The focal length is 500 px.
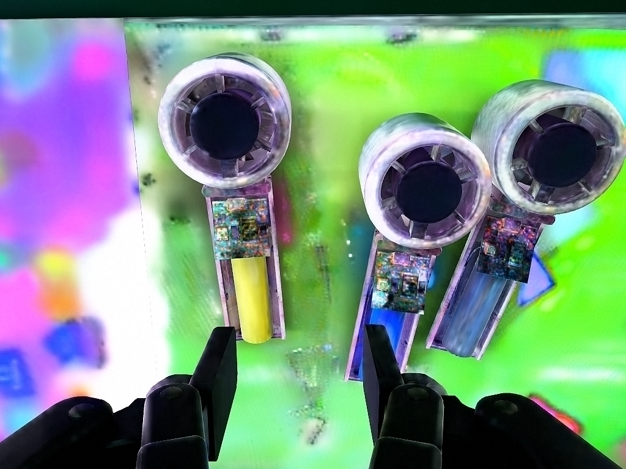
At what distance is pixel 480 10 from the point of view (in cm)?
27.4

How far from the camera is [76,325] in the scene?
0.994 feet

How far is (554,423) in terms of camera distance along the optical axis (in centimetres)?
10.2

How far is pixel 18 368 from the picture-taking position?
309mm

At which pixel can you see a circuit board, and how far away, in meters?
(241, 222), 0.256 meters

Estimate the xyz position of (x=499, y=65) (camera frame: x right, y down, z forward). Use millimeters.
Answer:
(102, -93, 274)

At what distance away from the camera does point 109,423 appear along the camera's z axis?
0.354ft

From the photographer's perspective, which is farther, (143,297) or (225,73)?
(143,297)

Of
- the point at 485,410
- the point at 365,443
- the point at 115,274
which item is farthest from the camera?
the point at 365,443

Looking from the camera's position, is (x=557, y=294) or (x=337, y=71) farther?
(x=557, y=294)

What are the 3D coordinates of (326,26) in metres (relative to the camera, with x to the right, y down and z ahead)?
(0.007, -0.112, 0.268)

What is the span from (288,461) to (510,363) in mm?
157

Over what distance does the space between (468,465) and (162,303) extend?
0.231 m

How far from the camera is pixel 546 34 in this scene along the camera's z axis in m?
0.270

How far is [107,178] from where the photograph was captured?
0.930ft

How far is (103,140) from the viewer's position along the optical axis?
279 millimetres

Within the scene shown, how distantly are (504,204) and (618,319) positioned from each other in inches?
5.00

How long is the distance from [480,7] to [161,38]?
175mm
